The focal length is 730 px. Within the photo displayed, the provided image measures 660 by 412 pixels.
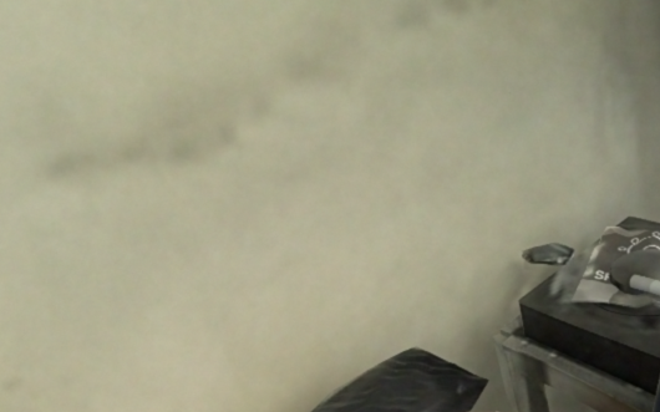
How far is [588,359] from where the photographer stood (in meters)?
1.067

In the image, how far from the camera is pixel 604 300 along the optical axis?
106.9 cm

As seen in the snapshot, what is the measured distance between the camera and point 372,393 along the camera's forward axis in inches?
35.24

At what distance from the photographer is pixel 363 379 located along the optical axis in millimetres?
936

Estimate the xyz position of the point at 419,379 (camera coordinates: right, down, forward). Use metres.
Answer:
(0.114, 0.221, 0.907)

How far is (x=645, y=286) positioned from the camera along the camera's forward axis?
1.042 m

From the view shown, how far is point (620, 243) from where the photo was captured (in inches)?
47.14

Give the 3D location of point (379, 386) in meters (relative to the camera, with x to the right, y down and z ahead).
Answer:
(0.063, 0.230, 0.905)

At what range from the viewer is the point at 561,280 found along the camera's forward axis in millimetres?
1166

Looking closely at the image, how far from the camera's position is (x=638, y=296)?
106.0cm

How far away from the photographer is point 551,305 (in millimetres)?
1116
